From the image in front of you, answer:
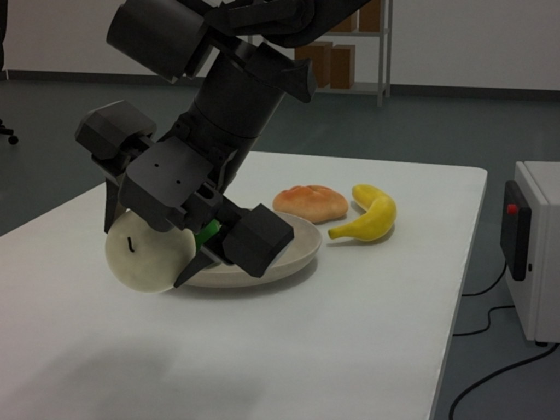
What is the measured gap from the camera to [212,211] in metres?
0.553

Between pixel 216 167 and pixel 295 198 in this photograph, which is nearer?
pixel 216 167

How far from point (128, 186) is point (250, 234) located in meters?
0.101

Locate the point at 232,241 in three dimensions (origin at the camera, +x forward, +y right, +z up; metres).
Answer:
(0.595, -0.036, -0.024)

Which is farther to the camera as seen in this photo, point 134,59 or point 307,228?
point 307,228

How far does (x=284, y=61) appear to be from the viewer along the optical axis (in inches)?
22.20

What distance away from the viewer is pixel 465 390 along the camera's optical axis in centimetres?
203.8

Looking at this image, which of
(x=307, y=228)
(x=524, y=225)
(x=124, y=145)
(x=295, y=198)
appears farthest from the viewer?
(x=524, y=225)

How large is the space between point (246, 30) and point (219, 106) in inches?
2.39

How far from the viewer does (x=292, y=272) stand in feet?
2.811

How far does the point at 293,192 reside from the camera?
42.15 inches

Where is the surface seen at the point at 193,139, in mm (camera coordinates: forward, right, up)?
(581, -64, 52)

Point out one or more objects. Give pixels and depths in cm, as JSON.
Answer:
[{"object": "yellow banana", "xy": [384, 214], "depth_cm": 98.2}]

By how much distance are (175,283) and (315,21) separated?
252 mm

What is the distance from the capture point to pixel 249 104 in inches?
22.09

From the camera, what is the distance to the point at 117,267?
63.7 centimetres

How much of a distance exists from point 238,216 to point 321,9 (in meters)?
0.175

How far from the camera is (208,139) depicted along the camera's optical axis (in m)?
0.577
